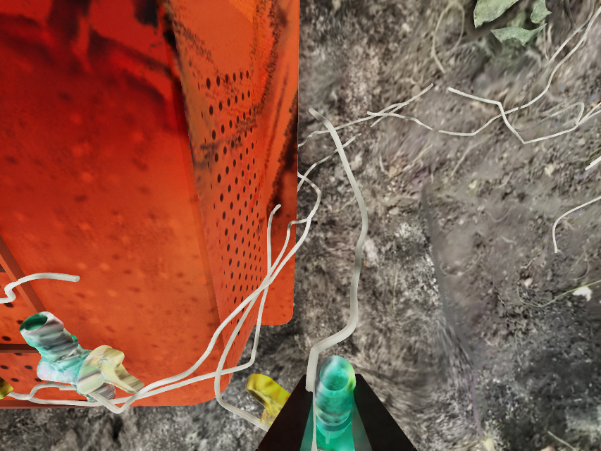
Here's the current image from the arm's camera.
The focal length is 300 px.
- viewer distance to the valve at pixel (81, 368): 7.4 inches
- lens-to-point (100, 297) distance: 7.4 inches
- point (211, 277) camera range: 7.2 inches
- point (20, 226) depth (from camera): 6.4 inches
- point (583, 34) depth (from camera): 12.2 inches
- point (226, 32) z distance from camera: 6.5 inches
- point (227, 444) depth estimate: 19.5 inches
